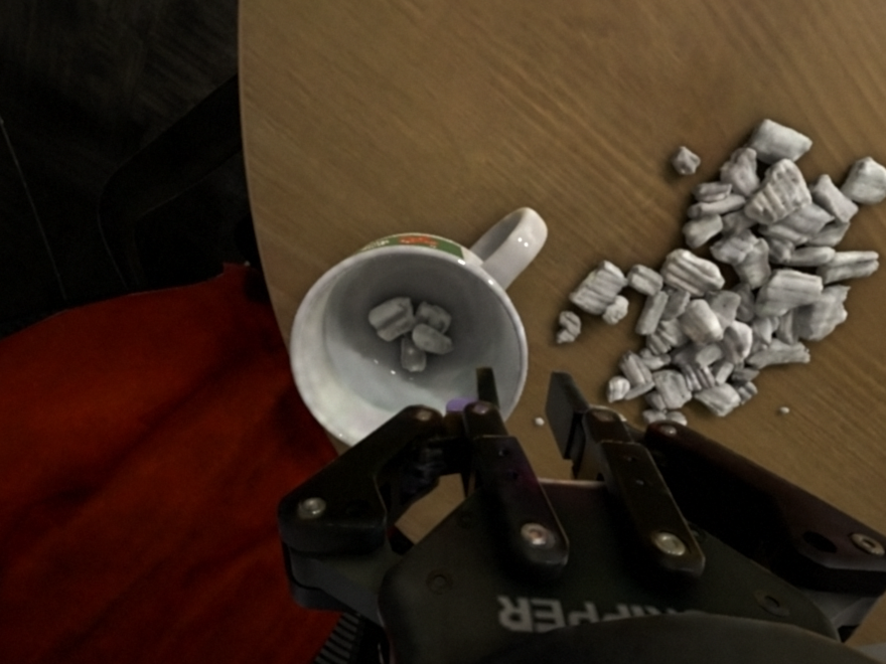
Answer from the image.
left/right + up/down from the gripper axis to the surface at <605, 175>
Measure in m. Move 0.060 m right and 0.089 m up.
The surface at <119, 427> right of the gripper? No.
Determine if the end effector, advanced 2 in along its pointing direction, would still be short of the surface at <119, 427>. No.
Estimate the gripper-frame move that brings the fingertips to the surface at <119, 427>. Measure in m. You'd move 0.231 m left, 0.049 m down and 0.036 m forward.
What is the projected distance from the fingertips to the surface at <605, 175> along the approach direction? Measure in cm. About 11.1 cm along the axis.
